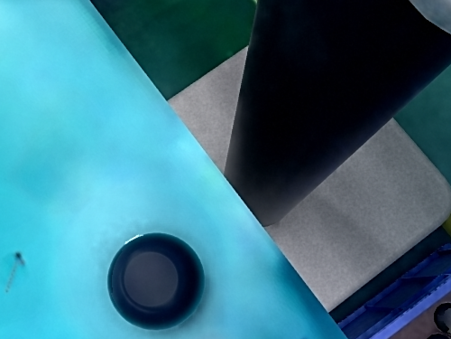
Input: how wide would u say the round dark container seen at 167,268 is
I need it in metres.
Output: It's about 0.06 m across.
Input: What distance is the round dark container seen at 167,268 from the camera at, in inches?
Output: 10 in, roughly.
